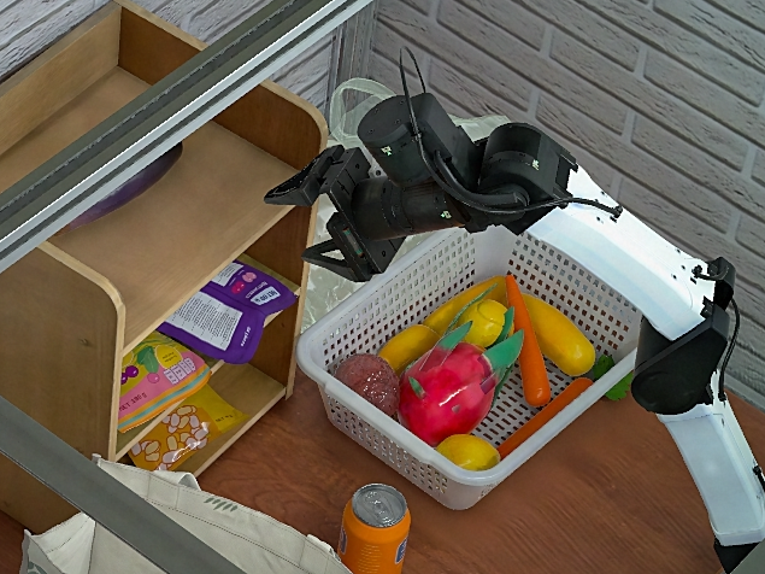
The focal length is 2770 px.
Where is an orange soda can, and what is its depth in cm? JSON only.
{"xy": [362, 532], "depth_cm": 268.8}
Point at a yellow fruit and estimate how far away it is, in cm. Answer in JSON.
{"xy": [572, 355], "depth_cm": 295.8}
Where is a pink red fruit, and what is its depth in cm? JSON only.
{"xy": [445, 405], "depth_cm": 283.8}
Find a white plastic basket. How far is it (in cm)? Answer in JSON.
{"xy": [310, 361], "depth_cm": 282.9}
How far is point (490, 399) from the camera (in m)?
2.880
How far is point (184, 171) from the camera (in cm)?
269.1
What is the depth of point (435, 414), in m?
2.840
